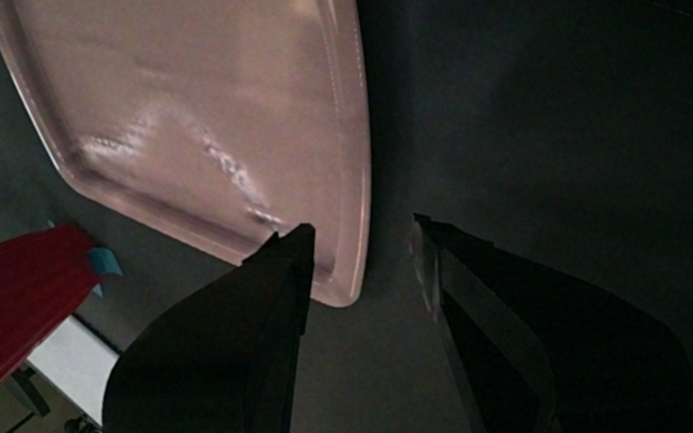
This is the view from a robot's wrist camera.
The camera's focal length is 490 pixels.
Prompt: Estimate the camera's range to pixel x=289, y=114.
1: 19 cm 2: 10 cm
Response: 1

Prompt: How far back from the lens is pixel x=390, y=53?
1: 10 cm 2: 7 cm 3: 15 cm
Response: 3

Prompt: Would you say pixel x=179, y=393 or pixel x=285, y=385 is farther from the camera?
1: pixel x=179, y=393 2: pixel x=285, y=385
Response: 2

Prompt: is pixel x=657, y=179 behind pixel x=397, y=79 depth-wise
1: Yes 2: No
Response: 2

Prompt: Tell me the distance from the viewpoint to pixel x=642, y=423.
1: 7 cm 2: 14 cm
Response: 1

Prompt: how far is it pixel x=657, y=179 to pixel x=397, y=79
1: 16 cm 2: 8 cm
Response: 2

